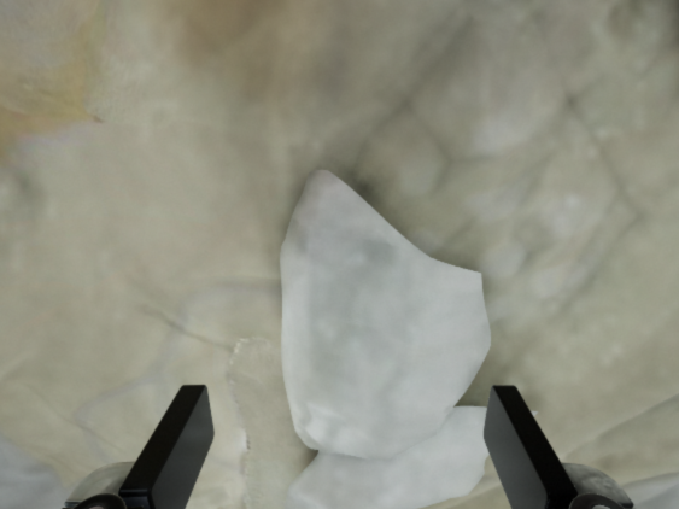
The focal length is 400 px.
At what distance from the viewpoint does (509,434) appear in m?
0.104

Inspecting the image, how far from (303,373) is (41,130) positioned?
0.424ft

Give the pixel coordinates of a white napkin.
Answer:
(380, 393)

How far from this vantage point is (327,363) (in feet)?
0.490

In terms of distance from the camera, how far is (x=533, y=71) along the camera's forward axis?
128mm

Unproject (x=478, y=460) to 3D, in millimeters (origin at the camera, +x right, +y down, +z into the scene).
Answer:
(66, 97, 185)

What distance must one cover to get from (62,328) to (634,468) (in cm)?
29.7

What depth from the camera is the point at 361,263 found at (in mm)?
133

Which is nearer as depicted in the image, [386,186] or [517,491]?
[517,491]

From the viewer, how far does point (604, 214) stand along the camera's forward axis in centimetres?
16.2

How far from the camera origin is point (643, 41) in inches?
5.23

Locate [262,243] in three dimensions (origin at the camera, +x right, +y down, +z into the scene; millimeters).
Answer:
(-27, -4, 142)

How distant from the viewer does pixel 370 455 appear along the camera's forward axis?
166 millimetres

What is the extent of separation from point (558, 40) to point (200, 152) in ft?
0.387

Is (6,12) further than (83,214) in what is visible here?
No

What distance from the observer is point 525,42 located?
0.404 ft

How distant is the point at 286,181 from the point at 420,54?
5.6 centimetres

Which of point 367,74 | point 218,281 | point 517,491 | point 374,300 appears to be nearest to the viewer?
point 517,491
